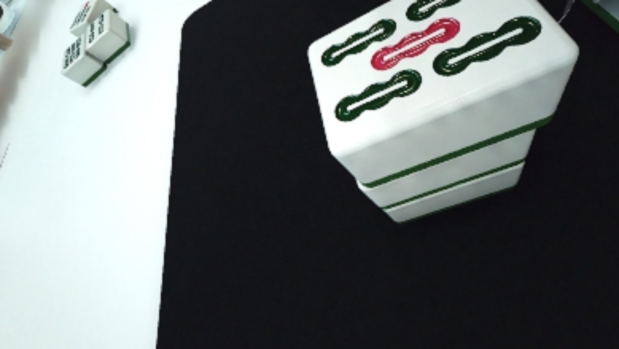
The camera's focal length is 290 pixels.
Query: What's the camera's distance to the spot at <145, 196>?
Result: 200 mm.
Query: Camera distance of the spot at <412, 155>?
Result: 59 mm.
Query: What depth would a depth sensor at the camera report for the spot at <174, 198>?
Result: 179 mm.
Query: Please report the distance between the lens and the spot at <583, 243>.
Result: 80 mm.
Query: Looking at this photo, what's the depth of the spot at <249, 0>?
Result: 223 mm.
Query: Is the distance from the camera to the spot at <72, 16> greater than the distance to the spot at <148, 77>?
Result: Yep.
